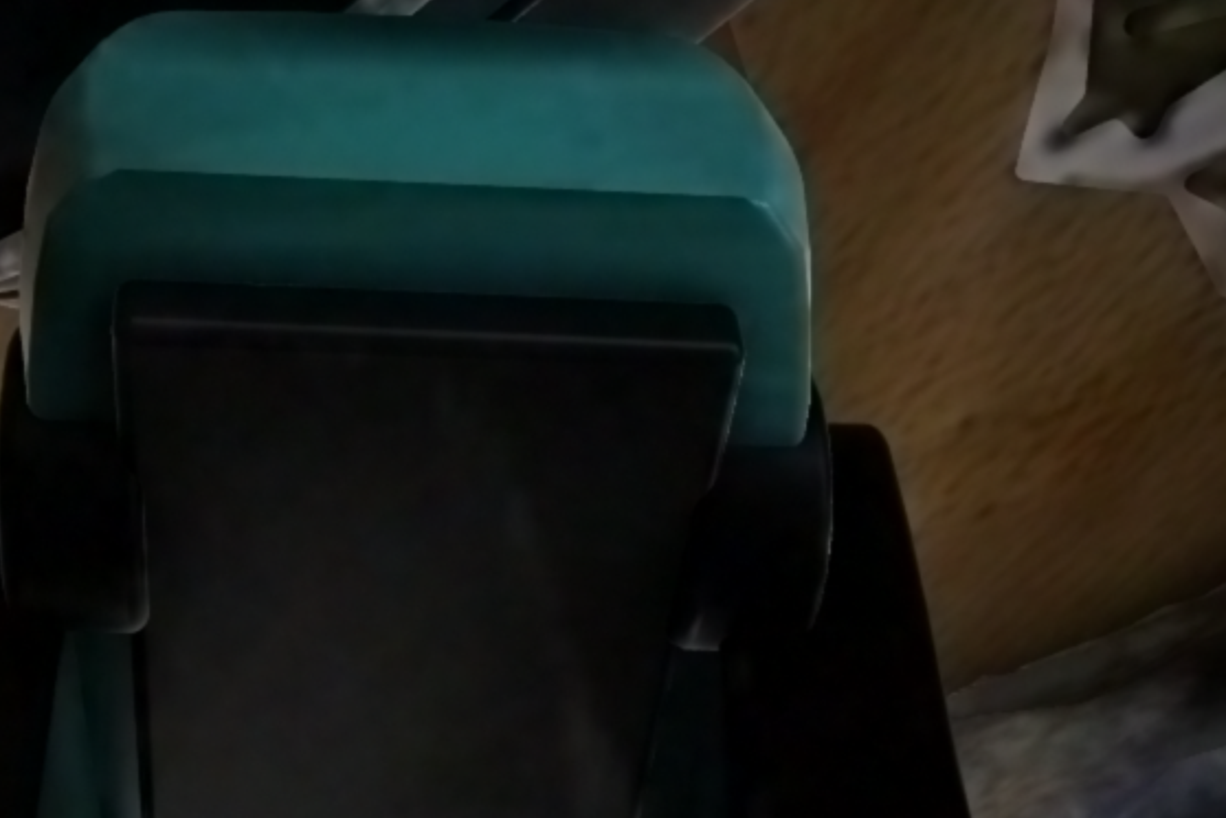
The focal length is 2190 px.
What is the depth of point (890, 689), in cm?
7.3
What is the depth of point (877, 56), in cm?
20.5
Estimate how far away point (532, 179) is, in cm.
6.8
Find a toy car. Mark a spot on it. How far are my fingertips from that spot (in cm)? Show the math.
Where the fingertips would meet: pixel (393, 581), depth ≈ 9.1 cm
Toy car: pixel (422, 717), depth ≈ 8.1 cm
Forward = object depth - fingertip depth = 8.1 - 9.1 = -1.0 cm
Right of the fingertips ≈ 0.1 cm
Down from the fingertips ≈ 0.4 cm
Total distance = √(forward² + right² + down²) = √((-1.0)² + 0.1² + 0.4²) = 1.1 cm
